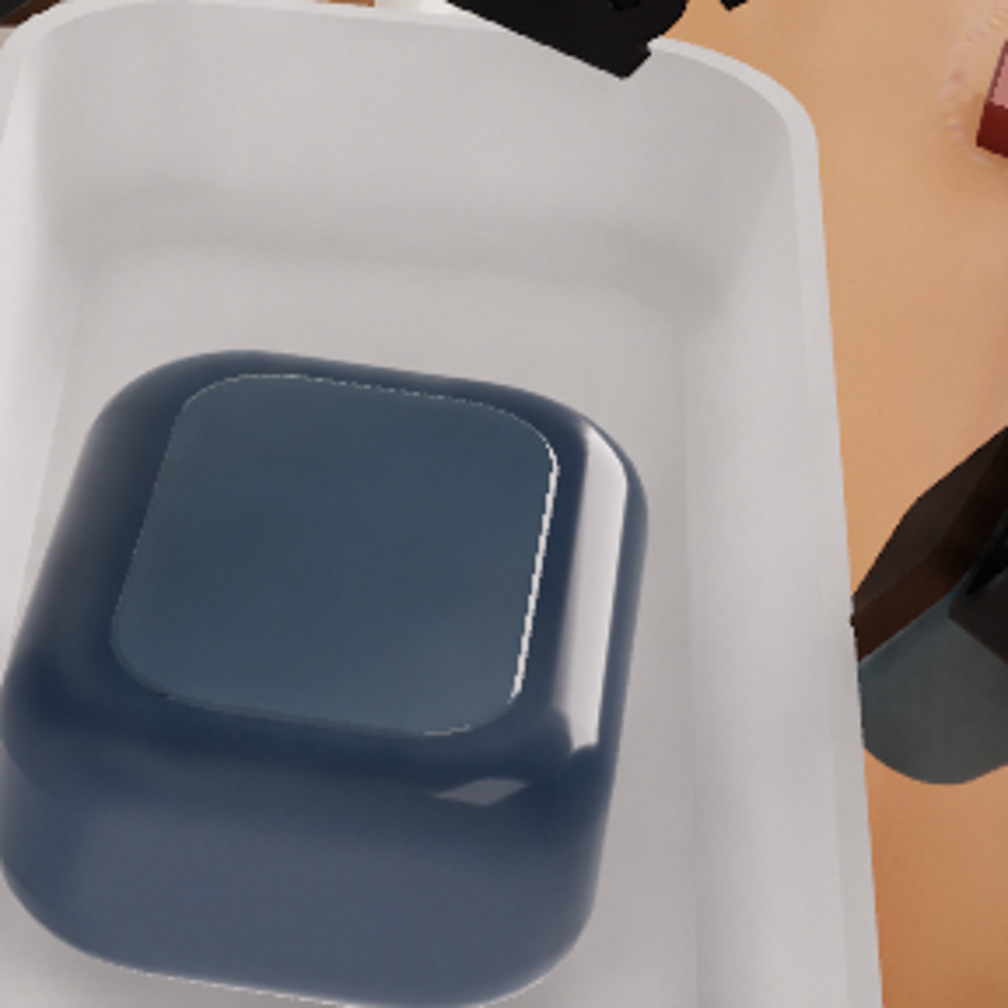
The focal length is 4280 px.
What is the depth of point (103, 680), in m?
0.324
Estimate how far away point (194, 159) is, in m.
0.426
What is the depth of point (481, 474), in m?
0.350
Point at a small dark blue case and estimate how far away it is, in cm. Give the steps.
Pixel: (337, 747)
Edge pixels: (18, 636), (622, 723)
Size in the image = √((622 - 18)² + (723 - 636)²) = 610 px
Physical size ≈ 4.7 cm
Distance = focal length × physical size / size in the image = 4280 × 4.7 / 610 = 33.0 cm
